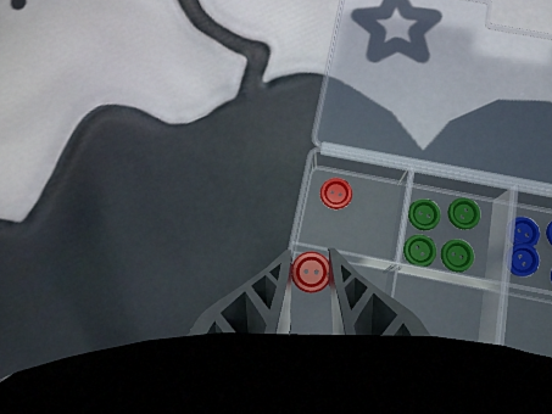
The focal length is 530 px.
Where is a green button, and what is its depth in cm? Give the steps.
Location: (419, 219)
Edges: (424, 198), (424, 231)
Span in the image = 231 - 198 = 33 px
Real span ≈ 1.1 cm
Distance = focal length * real span / span in the image = 530 * 1.1 / 33 = 17.7 cm
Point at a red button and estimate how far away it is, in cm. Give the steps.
Location: (301, 279)
Edges: (310, 252), (310, 293)
Span in the image = 293 - 252 = 41 px
Real span ≈ 1.1 cm
Distance = focal length * real span / span in the image = 530 * 1.1 / 41 = 14.2 cm
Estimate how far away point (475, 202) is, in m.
0.18
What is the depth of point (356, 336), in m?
0.02
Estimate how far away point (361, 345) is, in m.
0.02
